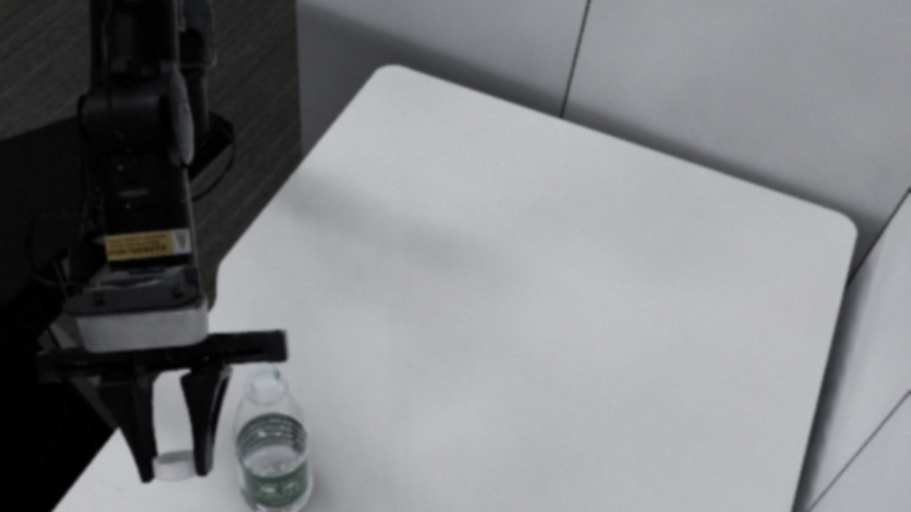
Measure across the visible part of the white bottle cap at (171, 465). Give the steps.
Physical span ~ 2.8 cm
Edge pixels: (152, 469), (195, 462)
Span in pixels = sqrt((195 - 152)**2 + (469 - 462)**2) = 44 px
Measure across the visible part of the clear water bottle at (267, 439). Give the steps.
Physical span ~ 5.8 cm
Edge pixels: (234, 442), (308, 437)
Span in pixels = sqrt((308 - 234)**2 + (442 - 437)**2) = 74 px
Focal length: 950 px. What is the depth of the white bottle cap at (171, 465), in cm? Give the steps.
Depth = focal length * physical span / span in pixels = 950 * 2.8 / 44 = 60.5 cm
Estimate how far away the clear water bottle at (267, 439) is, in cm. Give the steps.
Depth = focal length * physical span / span in pixels = 950 * 5.8 / 74 = 74.5 cm
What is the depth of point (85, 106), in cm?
59.9
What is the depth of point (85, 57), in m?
2.363
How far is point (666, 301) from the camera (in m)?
0.987
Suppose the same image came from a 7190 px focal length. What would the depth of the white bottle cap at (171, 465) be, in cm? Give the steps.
Depth = focal length * physical span / span in pixels = 7190 * 2.8 / 44 = 457.5 cm
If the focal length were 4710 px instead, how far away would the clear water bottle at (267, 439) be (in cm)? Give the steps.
Depth = focal length * physical span / span in pixels = 4710 * 5.8 / 74 = 369.2 cm
